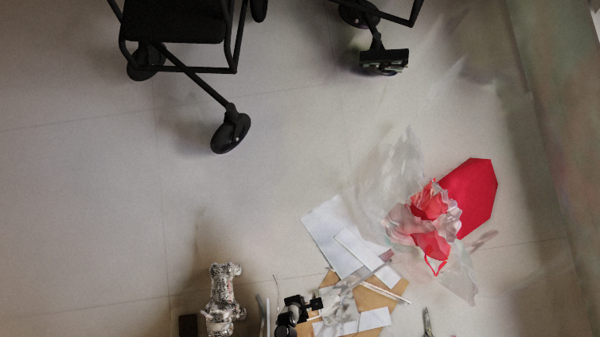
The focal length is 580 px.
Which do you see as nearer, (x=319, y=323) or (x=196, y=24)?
(x=196, y=24)

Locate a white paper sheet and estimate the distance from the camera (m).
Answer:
[332, 209], 2.376 m

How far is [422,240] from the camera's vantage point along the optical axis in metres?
2.249

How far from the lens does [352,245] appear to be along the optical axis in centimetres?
232.2

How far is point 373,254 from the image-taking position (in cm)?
231.0

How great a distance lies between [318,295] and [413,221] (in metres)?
0.467

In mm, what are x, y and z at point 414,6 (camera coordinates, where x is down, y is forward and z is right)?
(-587, 2133, 418)

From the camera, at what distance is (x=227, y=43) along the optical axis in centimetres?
207.8

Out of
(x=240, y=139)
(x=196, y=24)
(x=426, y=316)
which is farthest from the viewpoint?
(x=240, y=139)

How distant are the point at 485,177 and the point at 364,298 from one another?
26.44 inches

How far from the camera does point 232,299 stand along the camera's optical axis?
2.173 m

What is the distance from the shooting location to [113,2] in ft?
6.552

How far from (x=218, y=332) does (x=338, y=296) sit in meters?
0.490

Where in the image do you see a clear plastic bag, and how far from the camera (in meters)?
(413, 225), 2.230 meters

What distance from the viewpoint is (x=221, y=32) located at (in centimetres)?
204.7

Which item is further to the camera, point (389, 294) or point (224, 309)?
point (389, 294)

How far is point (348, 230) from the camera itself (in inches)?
92.24

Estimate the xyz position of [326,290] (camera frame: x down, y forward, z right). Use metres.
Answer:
(0.480, 2.279, 0.105)

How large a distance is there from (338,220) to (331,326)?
1.373ft
